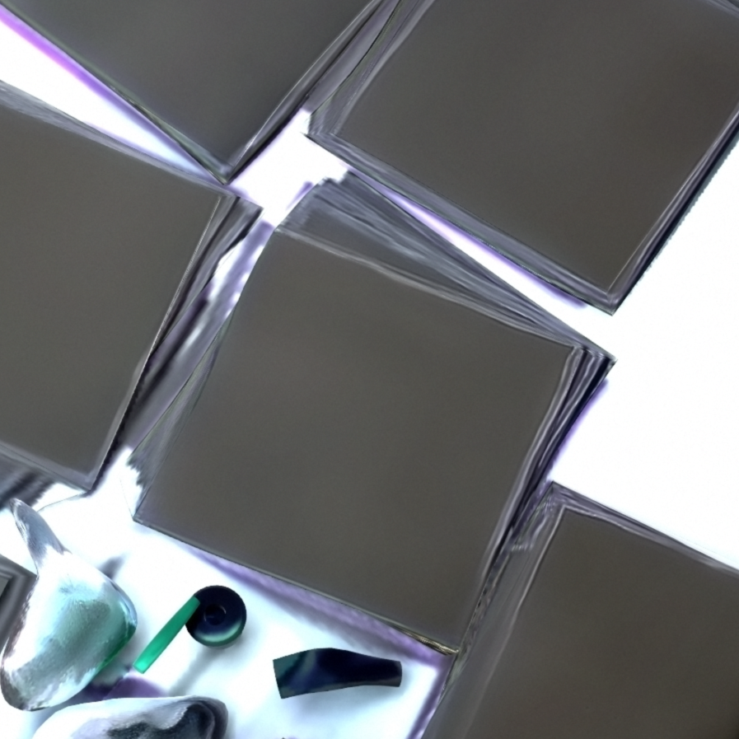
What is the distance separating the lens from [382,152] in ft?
5.135

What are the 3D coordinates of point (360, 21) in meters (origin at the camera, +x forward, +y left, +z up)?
(1.593, 0.006, 0.215)

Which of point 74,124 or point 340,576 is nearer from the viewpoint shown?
point 340,576

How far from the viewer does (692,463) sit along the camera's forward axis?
150.3 centimetres

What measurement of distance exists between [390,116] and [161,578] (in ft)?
1.038

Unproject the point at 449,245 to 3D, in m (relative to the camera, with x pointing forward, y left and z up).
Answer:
(1.549, -0.048, 0.075)

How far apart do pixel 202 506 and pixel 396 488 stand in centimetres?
11.3

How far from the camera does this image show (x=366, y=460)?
1.500m

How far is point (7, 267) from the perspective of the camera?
1545mm

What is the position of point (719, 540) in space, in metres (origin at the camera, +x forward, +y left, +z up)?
(1.488, -0.202, -0.098)

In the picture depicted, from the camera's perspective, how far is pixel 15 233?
1.552m

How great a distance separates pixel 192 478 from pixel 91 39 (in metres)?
0.289

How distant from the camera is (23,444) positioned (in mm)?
1510

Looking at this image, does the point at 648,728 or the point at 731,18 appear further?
the point at 731,18

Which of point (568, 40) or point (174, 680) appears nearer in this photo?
point (174, 680)

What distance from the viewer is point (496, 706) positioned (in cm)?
144.6

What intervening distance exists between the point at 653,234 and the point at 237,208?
0.250 meters

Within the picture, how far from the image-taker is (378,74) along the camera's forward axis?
158.2 centimetres

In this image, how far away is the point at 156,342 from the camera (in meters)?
1.533

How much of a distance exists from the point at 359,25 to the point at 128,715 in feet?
1.493

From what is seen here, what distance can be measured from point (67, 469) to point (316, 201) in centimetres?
22.1
